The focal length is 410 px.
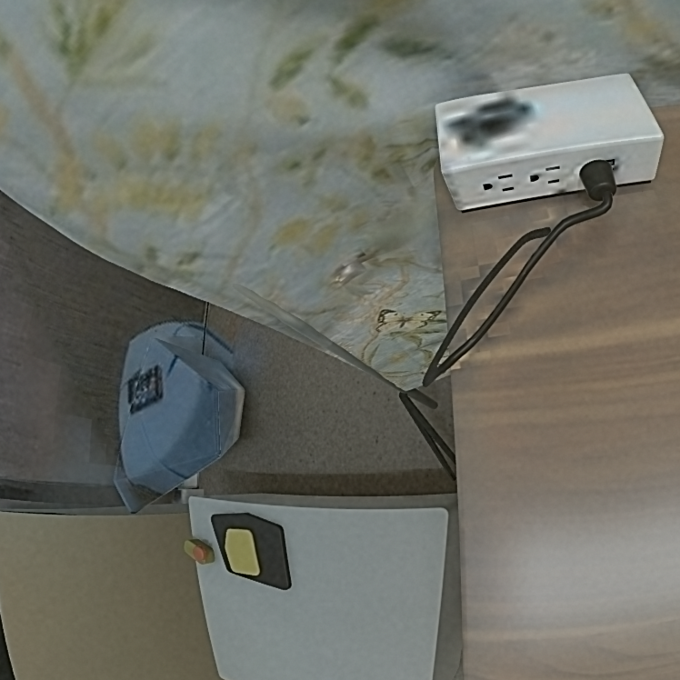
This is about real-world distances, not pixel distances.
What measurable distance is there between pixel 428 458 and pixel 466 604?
3.018 ft

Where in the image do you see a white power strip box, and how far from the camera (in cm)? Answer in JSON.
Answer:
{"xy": [565, 147], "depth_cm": 18.7}

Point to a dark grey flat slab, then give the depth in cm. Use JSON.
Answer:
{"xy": [262, 552], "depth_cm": 87.5}

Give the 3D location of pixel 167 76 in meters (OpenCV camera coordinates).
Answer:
(-0.099, -0.138, 0.179)

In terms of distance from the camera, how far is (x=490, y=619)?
186 mm

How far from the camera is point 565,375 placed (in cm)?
20.4

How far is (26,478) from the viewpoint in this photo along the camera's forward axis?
0.833 m

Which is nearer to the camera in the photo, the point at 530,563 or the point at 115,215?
the point at 530,563

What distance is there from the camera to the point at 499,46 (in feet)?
0.589

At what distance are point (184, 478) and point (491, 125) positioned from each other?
1.095 meters

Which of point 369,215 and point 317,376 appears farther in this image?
point 317,376

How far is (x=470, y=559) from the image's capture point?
0.202 metres

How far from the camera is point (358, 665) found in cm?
71.2

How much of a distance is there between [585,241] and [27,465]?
4.045 ft

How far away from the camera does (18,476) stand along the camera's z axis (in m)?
0.811

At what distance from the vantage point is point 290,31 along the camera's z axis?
176 millimetres

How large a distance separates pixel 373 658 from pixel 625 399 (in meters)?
0.841

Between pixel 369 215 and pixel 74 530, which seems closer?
pixel 369 215

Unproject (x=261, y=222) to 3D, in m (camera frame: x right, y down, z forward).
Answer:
(-0.064, -0.092, 0.314)
